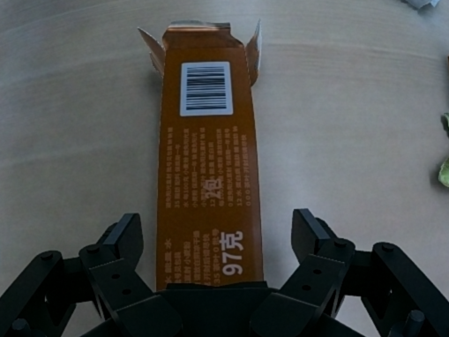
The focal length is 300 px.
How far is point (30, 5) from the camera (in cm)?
26.5
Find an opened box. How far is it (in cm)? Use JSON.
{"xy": [196, 213], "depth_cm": 14.0}
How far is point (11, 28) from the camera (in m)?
0.254
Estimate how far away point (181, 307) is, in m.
0.079
